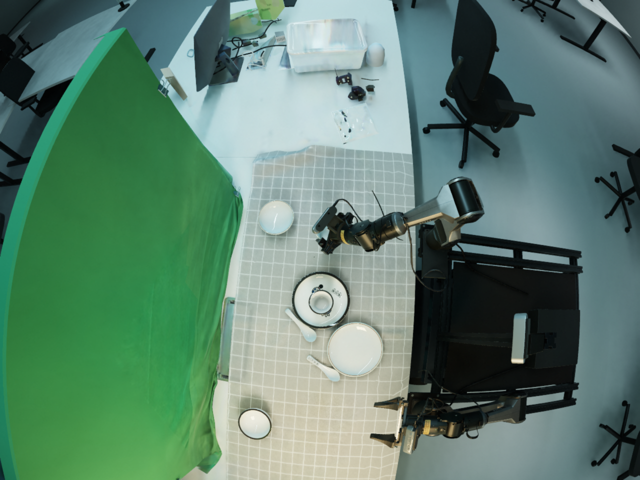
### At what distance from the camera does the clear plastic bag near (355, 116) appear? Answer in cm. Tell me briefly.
Roughly 116.0 cm from the viewpoint.

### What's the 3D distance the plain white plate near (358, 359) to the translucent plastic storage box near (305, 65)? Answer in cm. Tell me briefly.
It's about 126.3 cm.

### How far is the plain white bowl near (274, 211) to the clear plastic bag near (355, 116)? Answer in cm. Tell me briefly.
Somewhere around 54.3 cm.

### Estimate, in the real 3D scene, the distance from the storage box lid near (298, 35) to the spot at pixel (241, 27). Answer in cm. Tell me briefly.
I get 43.0 cm.

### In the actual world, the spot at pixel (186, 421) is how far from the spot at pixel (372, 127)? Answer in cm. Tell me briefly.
Roughly 125.0 cm.

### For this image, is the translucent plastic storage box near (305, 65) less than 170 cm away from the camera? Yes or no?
yes

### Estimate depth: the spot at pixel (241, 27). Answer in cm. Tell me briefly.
Approximately 130.2 cm.

